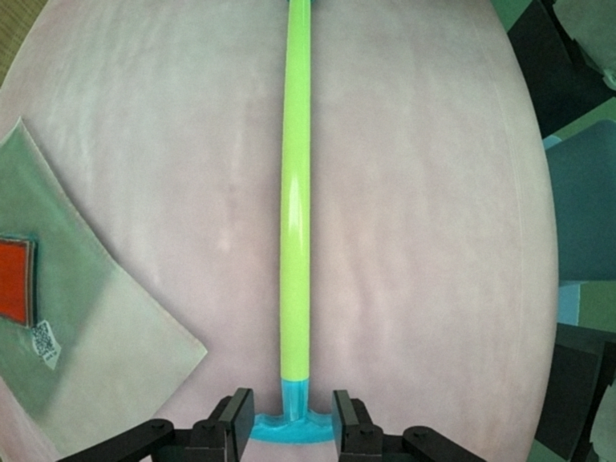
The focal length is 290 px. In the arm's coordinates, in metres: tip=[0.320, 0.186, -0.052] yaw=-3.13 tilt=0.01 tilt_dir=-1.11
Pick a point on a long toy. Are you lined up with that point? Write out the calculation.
Long toy: at (299, 426)
Where the gripper would land: (295, 380)
Gap right in the picture ~ 0.002 m
Gap up in the picture ~ -0.036 m
Picture right, in the arm's axes = (cos(yaw), sin(yaw)) = (cos(-3.13), sin(-3.13)) = (-1.000, -0.012)
Picture up, in the arm's axes = (-sin(yaw), cos(yaw)) = (0.012, -1.000)
Move = gap right * picture right + gap up * picture up = 0.002 * (-1.000, -0.012) + (-0.036) * (0.012, -1.000) = (-0.002, 0.036) m
Goal = tip + move = (0.320, 0.186) + (-0.002, 0.036) = (0.318, 0.222) m
Length of the move = sqrt((-0.002)**2 + 0.036**2) = 0.036 m
Lined up (within 0.02 m)? 0.036 >= 0.02, so no
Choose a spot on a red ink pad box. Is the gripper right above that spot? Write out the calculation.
Red ink pad box: at (35, 325)
Where the gripper would land: (295, 380)
Gap right in the picture ~ -0.235 m
Gap up in the picture ~ 0.008 m
Picture right, in the arm's axes = (cos(yaw), sin(yaw)) = (cos(-3.13), sin(-3.13)) = (-1.000, -0.012)
Picture up, in the arm's axes = (-sin(yaw), cos(yaw)) = (0.012, -1.000)
Move = gap right * picture right + gap up * picture up = -0.235 * (-1.000, -0.012) + 0.008 * (0.012, -1.000) = (0.235, -0.005) m
Goal = tip + move = (0.320, 0.186) + (0.235, -0.005) = (0.555, 0.181) m
Length of the move = sqrt(0.235**2 + (-0.005)**2) = 0.235 m
Lined up (within 0.02 m)? 0.235 >= 0.02, so no
